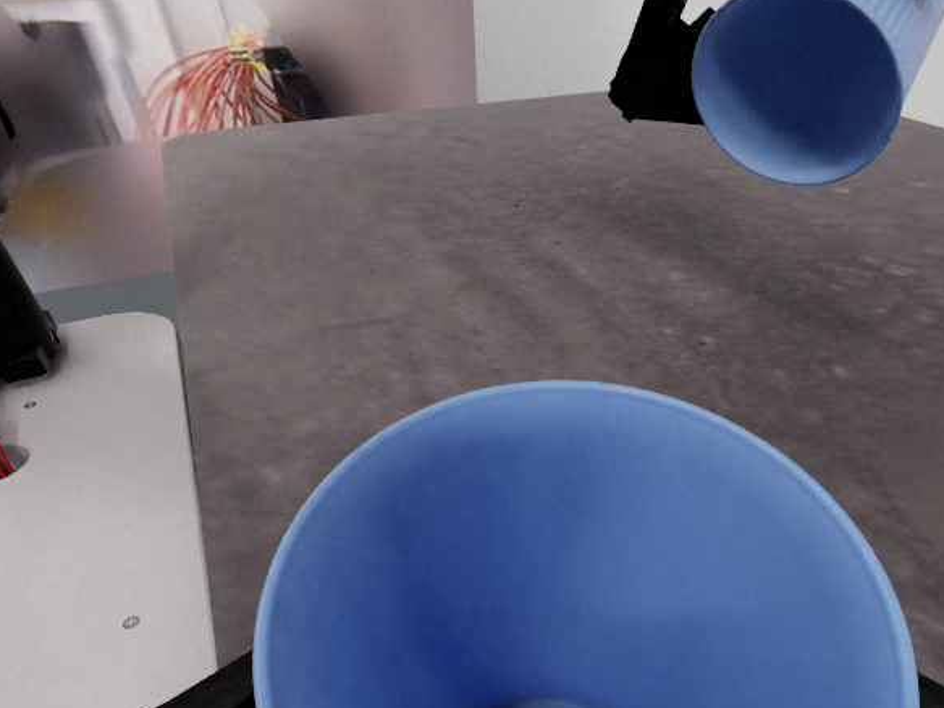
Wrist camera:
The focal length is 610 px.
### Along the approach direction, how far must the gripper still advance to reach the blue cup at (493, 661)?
I'd say 0.026 m.

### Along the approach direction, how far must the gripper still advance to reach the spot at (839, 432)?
I'd say 0.158 m.

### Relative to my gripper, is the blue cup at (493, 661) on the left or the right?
Confirmed: left.

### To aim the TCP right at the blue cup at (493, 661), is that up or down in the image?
Move down in the image.

